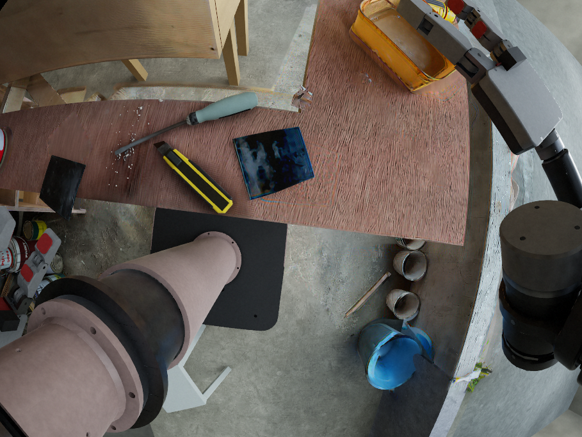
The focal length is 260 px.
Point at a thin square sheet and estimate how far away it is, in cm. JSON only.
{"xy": [259, 154], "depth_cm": 36.3}
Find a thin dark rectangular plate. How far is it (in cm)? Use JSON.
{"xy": [67, 172], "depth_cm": 29.9}
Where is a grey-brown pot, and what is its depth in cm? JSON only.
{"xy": [399, 301], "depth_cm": 126.0}
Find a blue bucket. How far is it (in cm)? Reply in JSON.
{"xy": [386, 345], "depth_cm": 125.7}
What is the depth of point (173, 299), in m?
0.288
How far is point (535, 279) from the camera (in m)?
0.124
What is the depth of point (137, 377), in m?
0.154
